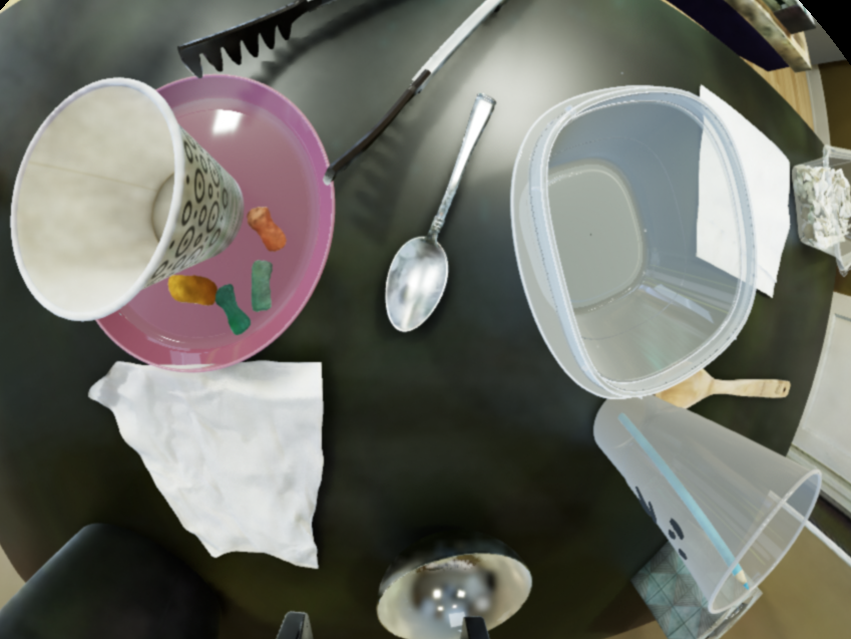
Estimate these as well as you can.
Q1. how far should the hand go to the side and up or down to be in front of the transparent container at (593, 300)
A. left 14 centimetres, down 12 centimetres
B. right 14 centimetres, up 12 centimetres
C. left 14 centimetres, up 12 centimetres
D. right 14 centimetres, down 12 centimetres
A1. B. right 14 centimetres, up 12 centimetres

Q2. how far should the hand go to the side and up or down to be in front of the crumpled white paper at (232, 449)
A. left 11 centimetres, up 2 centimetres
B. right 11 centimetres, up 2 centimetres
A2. A. left 11 centimetres, up 2 centimetres

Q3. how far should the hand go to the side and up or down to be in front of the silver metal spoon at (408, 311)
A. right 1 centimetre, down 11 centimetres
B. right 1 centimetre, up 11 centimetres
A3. B. right 1 centimetre, up 11 centimetres

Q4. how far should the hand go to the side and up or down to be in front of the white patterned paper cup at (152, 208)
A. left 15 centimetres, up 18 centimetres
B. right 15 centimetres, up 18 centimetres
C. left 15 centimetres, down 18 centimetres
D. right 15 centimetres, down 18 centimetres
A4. A. left 15 centimetres, up 18 centimetres

